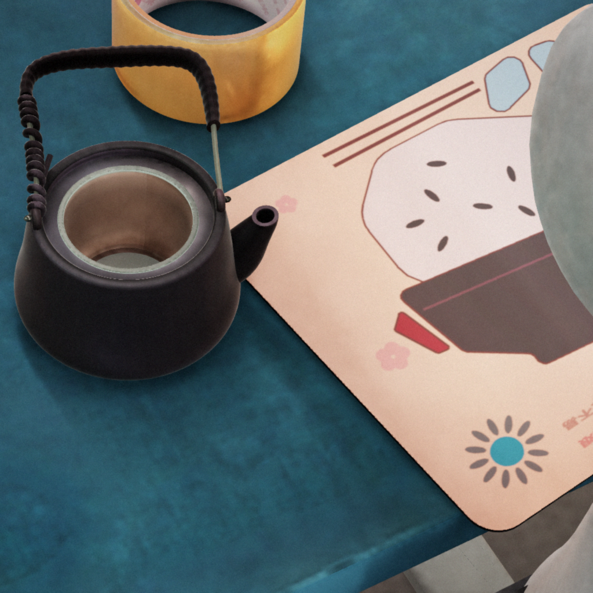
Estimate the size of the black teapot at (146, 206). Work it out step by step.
Physical size ~ 14.0 cm
Edges: (144, 379), (149, 44)
Size in the image = sqrt((149 - 144)**2 + (379 - 44)**2) = 335 px
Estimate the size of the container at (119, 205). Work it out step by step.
Physical size ~ 5.8 cm
Edges: (57, 219), (199, 219)
Size in the image = 199 - 57 = 142 px
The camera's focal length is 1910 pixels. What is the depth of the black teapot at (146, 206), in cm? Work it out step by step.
Depth = focal length * physical size / size in the image = 1910 * 14.0 / 335 = 79.8 cm
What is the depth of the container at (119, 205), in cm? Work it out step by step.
Depth = focal length * physical size / size in the image = 1910 * 5.8 / 142 = 78.0 cm
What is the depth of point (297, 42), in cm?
89.8
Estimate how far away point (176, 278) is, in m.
0.759
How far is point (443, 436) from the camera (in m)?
0.796
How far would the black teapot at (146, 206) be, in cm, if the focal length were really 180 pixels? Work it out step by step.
Depth = focal length * physical size / size in the image = 180 * 14.0 / 335 = 7.5 cm
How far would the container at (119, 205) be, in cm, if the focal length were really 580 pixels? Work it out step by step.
Depth = focal length * physical size / size in the image = 580 * 5.8 / 142 = 23.7 cm
